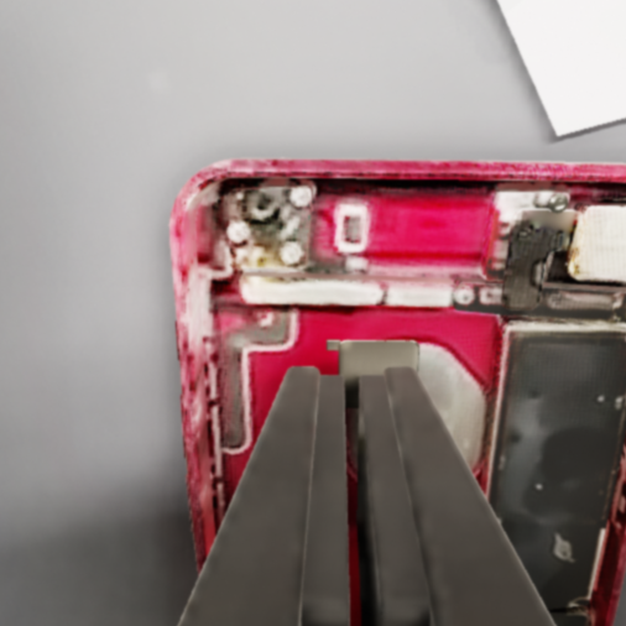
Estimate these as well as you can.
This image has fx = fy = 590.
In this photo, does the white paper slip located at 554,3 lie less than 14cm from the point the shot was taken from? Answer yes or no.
yes
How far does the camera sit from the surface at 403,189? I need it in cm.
7.7cm
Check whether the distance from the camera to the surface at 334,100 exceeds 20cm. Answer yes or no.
no
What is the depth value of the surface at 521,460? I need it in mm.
82mm
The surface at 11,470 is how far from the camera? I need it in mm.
93mm
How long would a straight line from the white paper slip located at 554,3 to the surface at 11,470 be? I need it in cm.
9.9cm
